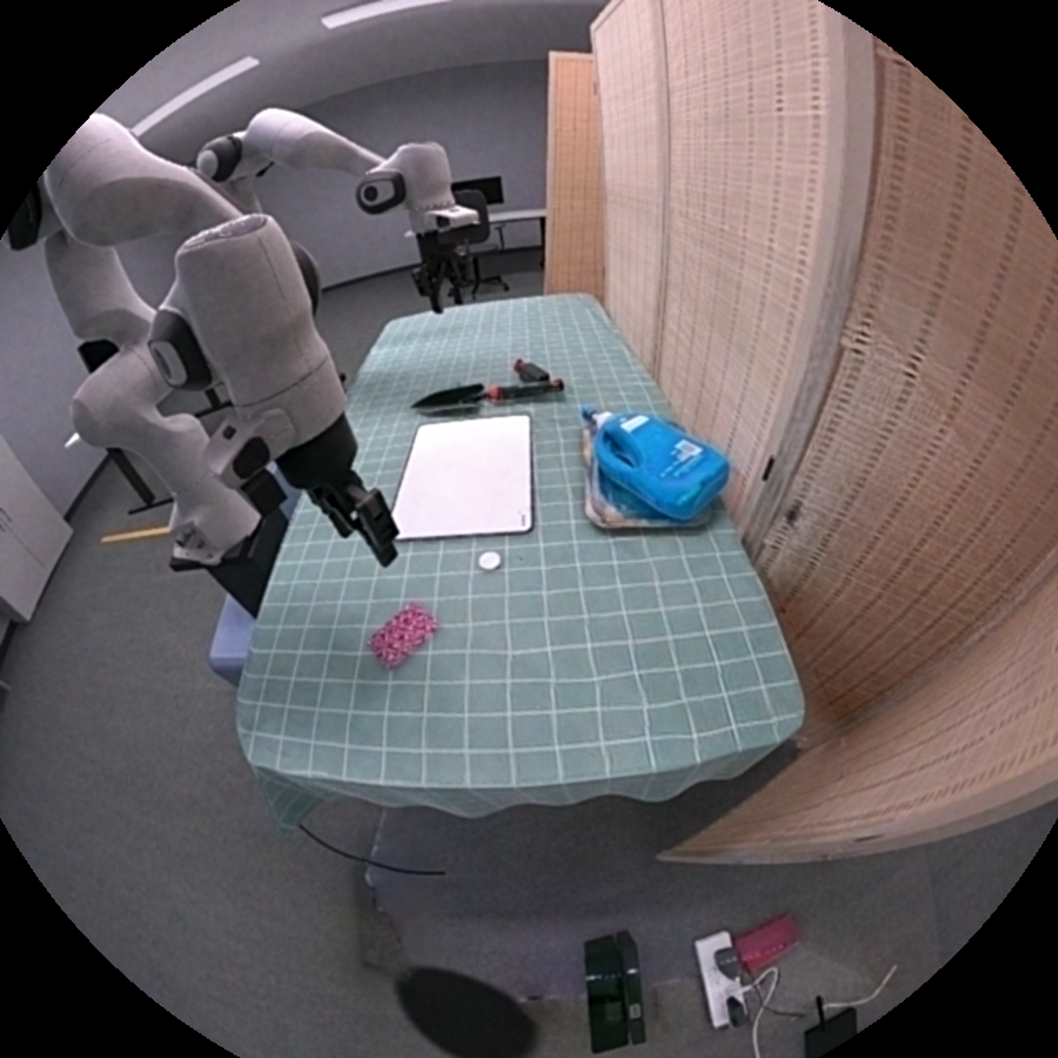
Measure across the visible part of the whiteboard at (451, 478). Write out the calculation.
Physical span ≈ 22.8 cm
Endpoints: (399, 482), (533, 474)
Span in the image = √((533 - 399)² + (482 - 474)²) = 134 px
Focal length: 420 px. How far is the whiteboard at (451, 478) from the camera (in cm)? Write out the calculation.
Distance from the camera = focal length · physical span / span in the image = 420 · 22.8 / 134 = 71.5 cm
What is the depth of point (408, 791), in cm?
38.6
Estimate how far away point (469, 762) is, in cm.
38.6
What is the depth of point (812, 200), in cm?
25.5
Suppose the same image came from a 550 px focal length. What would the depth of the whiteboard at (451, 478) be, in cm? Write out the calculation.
Distance from the camera = focal length · physical span / span in the image = 550 · 22.8 / 134 = 93.6 cm
